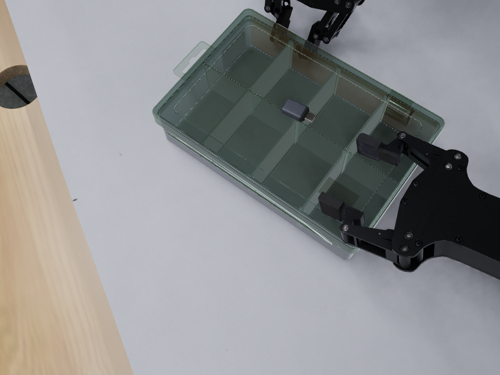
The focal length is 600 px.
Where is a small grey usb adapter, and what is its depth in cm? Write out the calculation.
Pixel: (291, 106)
Edges: (284, 105), (314, 119)
Size in pixels = √((314 − 284)² + (119 − 105)²) = 33 px
True size ≈ 2.6 cm
Distance = focal length × true size ÷ size in pixels = 600 × 2.6 ÷ 33 = 47.3 cm
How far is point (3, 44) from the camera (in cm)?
61.2
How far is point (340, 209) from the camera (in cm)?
42.2
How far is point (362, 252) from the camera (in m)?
0.478
